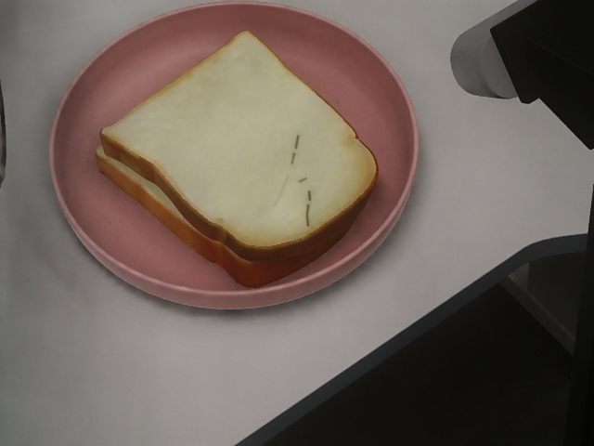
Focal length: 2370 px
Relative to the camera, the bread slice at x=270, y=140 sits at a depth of 1.32 metres.
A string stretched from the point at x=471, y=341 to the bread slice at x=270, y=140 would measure 0.88 metres.
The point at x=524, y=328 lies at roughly 2.17 metres from the camera.
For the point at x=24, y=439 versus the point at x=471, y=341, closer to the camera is the point at x=24, y=439.
